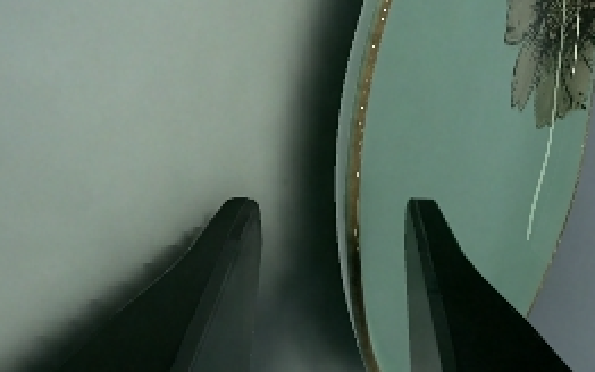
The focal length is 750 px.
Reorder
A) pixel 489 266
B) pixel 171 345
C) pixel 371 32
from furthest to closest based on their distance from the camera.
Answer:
pixel 489 266 → pixel 371 32 → pixel 171 345

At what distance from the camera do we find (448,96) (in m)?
0.227

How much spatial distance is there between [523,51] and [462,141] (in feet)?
0.186

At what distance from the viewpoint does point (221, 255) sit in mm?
143

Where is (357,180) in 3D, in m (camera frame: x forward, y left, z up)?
(0.159, -0.013, 0.001)

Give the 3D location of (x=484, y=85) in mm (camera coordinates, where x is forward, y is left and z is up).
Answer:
(249, -63, 34)

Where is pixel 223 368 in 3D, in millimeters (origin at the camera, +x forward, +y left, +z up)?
(138, 13, -32)

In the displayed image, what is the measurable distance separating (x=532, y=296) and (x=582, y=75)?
0.313 feet

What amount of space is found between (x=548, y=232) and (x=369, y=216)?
0.142 m

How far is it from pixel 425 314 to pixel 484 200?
0.149 meters

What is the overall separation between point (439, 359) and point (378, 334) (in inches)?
3.61

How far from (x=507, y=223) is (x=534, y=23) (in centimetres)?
7.9

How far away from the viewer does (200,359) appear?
0.122 m

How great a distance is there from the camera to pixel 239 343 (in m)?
0.151

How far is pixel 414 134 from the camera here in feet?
0.697

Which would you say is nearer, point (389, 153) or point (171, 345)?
point (171, 345)

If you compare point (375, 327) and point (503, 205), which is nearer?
point (375, 327)

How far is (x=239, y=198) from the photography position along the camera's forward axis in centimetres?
16.4

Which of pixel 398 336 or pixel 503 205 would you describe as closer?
pixel 398 336

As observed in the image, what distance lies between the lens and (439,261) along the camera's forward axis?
139 millimetres

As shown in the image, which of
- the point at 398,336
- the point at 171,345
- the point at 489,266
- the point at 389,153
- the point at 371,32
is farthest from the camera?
the point at 489,266

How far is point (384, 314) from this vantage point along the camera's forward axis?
0.704 feet

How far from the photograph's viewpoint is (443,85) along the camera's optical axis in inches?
8.75
